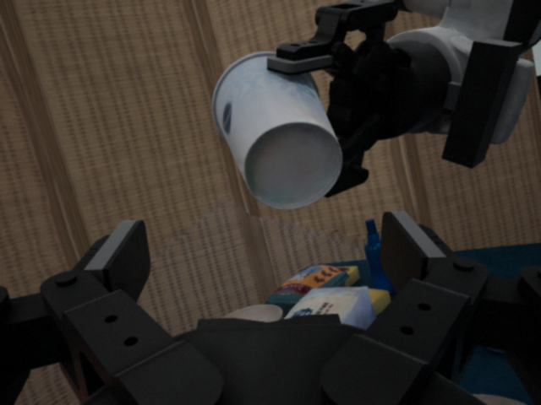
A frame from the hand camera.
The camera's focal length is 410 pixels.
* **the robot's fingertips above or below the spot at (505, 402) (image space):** above
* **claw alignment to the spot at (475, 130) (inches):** right by 6 and up by 0
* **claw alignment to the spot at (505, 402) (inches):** right by 8 and down by 9
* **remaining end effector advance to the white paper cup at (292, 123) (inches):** 2
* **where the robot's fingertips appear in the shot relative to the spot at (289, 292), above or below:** above
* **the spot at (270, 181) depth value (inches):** 9
